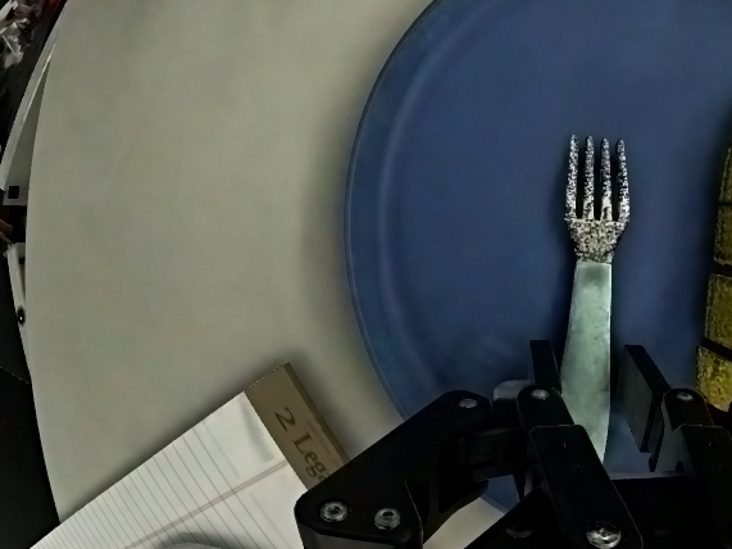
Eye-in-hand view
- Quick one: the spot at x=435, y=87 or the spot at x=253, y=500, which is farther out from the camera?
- the spot at x=253, y=500
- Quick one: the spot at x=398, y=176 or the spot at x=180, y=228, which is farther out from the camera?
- the spot at x=180, y=228
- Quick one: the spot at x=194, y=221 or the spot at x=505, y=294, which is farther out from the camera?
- the spot at x=194, y=221
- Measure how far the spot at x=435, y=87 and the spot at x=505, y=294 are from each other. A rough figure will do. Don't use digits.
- eight centimetres
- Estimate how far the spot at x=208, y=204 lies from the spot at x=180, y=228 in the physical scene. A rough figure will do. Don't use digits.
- two centimetres
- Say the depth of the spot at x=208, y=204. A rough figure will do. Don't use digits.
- twenty centimetres
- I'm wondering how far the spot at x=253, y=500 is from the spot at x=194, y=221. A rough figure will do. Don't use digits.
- twelve centimetres
